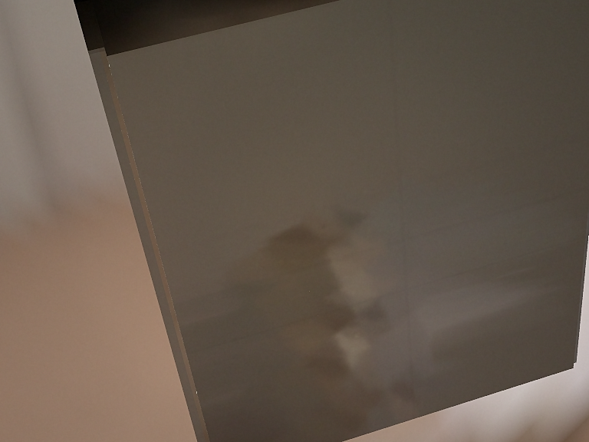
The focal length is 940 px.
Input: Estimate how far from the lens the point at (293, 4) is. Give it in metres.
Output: Maybe 3.43 metres.
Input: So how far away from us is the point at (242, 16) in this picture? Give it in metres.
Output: 3.40 metres.
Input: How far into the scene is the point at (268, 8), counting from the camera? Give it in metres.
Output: I'd estimate 3.41 metres.
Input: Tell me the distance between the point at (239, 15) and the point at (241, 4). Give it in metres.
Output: Roughly 0.04 metres in a straight line.
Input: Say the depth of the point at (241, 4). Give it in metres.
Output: That's 3.37 metres.
